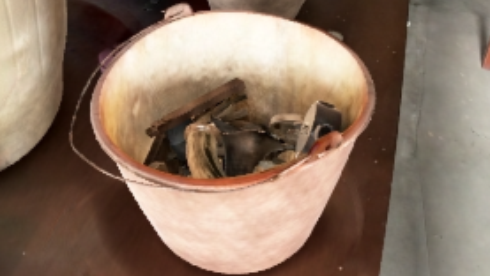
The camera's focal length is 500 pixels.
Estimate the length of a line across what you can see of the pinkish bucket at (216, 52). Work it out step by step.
Actual size ~ 24.0 cm
Edge pixels: (99, 63), (334, 187)
Apparent size = sqrt((334 - 99)**2 + (187 - 63)**2) = 266 px
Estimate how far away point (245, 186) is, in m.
0.355
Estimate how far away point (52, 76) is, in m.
0.543
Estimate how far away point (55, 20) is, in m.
0.505
